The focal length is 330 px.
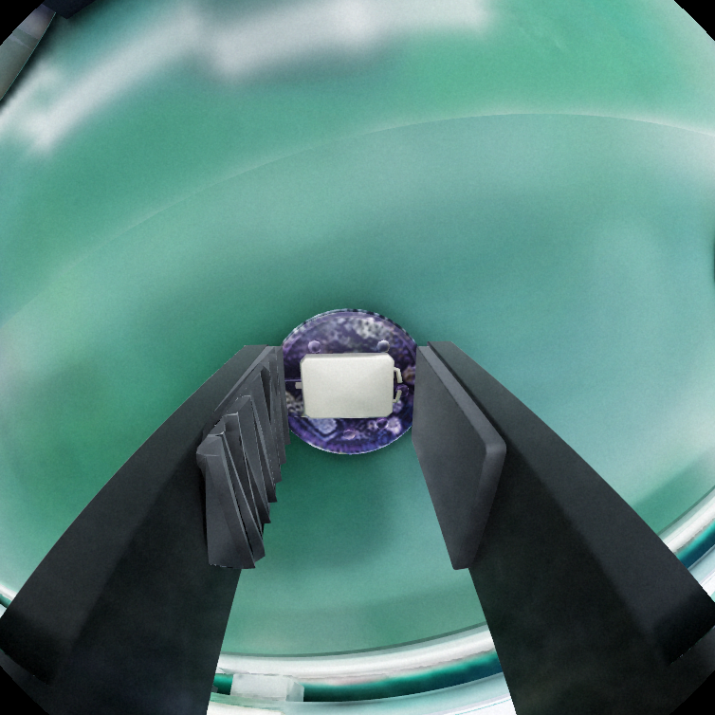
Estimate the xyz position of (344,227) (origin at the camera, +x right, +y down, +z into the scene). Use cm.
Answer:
(-0.3, -3.5, 8.2)

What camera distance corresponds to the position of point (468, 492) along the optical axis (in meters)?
0.043

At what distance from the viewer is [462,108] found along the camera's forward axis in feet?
0.234

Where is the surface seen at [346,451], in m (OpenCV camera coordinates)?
(-0.003, 0.028, 0.095)

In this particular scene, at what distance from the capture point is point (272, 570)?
0.412ft

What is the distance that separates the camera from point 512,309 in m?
0.091

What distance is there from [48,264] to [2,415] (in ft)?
0.342

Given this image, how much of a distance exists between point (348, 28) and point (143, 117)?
0.224 feet

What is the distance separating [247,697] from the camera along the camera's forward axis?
157 millimetres

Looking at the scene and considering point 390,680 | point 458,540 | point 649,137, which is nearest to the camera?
point 458,540

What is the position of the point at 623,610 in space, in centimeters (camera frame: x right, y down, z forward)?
(2.0, 1.9, 1.3)

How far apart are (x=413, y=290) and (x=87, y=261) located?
0.354 ft

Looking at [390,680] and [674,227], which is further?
[390,680]

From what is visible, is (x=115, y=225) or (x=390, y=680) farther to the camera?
(x=390, y=680)

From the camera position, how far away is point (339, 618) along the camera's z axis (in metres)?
0.142

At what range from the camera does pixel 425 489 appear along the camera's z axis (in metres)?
0.111

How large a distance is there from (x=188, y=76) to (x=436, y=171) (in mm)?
83

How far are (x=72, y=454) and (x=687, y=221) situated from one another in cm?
29.1

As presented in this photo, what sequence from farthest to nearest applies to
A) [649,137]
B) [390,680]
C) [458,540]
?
[390,680] > [649,137] > [458,540]

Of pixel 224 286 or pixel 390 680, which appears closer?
pixel 224 286

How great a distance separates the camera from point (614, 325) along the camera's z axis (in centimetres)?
9.3

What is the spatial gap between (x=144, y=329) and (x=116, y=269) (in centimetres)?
2.2

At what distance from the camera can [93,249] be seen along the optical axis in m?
0.080
